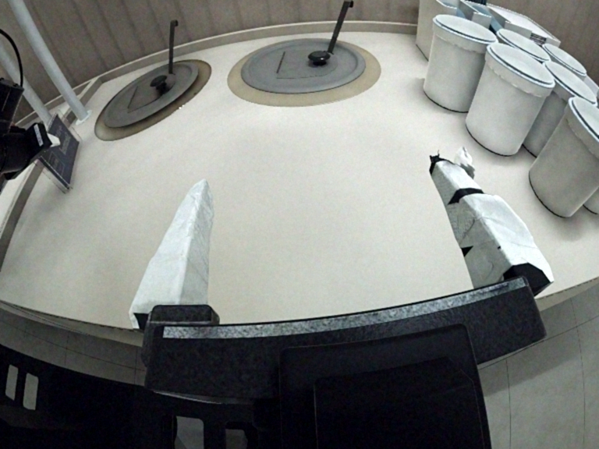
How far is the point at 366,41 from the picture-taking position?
52.1cm

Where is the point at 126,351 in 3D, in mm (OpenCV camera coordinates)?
(-890, 653, 1088)

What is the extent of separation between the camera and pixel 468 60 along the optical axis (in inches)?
11.24

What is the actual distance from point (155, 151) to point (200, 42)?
0.406 metres

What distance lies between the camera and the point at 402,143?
1.115 feet

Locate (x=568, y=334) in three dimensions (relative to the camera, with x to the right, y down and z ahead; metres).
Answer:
(1.481, 0.602, 0.863)

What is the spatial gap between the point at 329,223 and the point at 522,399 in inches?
55.48

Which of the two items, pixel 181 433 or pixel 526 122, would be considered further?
pixel 181 433

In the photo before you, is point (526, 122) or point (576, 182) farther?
point (526, 122)

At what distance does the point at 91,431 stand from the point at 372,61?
74.5 cm

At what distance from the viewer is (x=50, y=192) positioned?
0.384 metres

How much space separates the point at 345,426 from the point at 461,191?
0.316ft

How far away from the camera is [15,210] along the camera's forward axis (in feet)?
1.164

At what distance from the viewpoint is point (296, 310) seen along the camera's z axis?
9.64 inches

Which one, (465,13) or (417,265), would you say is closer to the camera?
(417,265)

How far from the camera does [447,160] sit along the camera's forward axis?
0.343 ft

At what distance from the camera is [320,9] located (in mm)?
528
